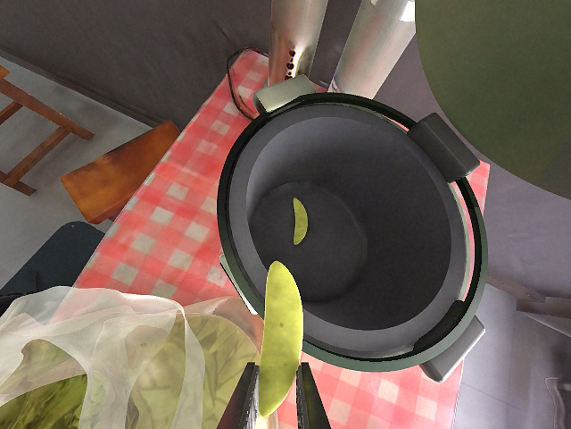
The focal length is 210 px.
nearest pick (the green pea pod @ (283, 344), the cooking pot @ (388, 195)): green pea pod
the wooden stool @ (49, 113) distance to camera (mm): 1010
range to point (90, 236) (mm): 832
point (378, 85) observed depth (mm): 412
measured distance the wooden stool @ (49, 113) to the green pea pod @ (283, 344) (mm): 1530
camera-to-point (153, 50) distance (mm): 734
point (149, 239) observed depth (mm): 406
